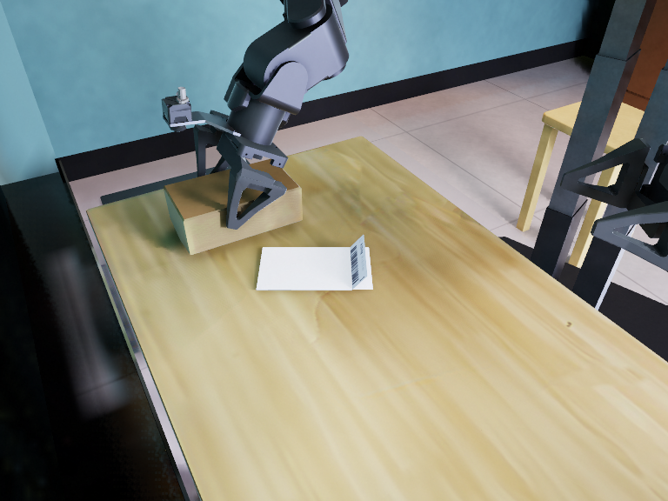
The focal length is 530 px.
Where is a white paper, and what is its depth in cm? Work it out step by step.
Pixel: (319, 262)
Edge pixels: (259, 268), (351, 268)
Size in pixels = 351 − 259 = 92 px
Actual size ≈ 10.7 cm
Depth = focal length × actual size ÷ size in pixels = 530 × 10.7 ÷ 92 = 61.6 cm
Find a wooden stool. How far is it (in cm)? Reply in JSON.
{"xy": [565, 123], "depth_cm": 163.5}
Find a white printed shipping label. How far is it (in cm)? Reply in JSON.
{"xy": [360, 263], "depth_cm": 61.1}
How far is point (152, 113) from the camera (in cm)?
223.1
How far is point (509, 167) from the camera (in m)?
2.32
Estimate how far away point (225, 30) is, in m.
2.20
